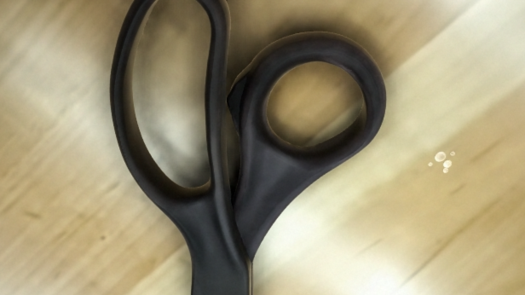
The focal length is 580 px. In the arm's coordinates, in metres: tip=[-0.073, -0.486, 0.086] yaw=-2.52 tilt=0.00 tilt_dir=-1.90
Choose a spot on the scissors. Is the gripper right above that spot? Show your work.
Scissors: pixel (274, 183)
Spot straight below the gripper: (247, 117)
Offset right in the picture ≈ 0.007 m
Offset up in the picture ≈ -0.020 m
Picture right, in the arm's axes = (cos(yaw), sin(yaw)) = (cos(-2.52), sin(-2.52)) = (-0.813, -0.582)
Picture up, in the arm's axes = (-sin(yaw), cos(yaw)) = (0.582, -0.813)
Move = offset right × picture right + offset up × picture up = 0.007 × (-0.813, -0.582) + (-0.020) × (0.582, -0.813) = (-0.017, 0.012) m
Target = tip + move = (-0.073, -0.486) + (-0.017, 0.012) = (-0.090, -0.474) m
Distance to move = √((-0.017)² + 0.012²) = 0.021 m
Lined up (within 0.02 m)? 0.021 ≥ 0.02, so no
